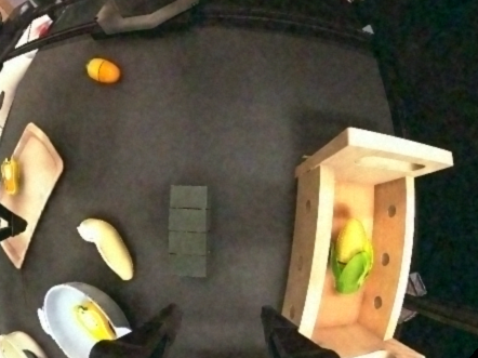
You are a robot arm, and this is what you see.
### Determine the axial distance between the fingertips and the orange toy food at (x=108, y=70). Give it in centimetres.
~11.9cm

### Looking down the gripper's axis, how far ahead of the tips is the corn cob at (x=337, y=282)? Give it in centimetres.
~4.9cm

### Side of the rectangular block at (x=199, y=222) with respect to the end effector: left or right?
left

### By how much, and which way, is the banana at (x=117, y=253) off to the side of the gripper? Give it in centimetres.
11.4cm left

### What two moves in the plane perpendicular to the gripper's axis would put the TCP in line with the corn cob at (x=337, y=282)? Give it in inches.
4.6in right and 0.7in down

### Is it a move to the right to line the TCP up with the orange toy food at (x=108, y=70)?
no

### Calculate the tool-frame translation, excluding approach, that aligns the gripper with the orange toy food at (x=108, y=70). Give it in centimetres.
16.5cm left and 23.5cm up

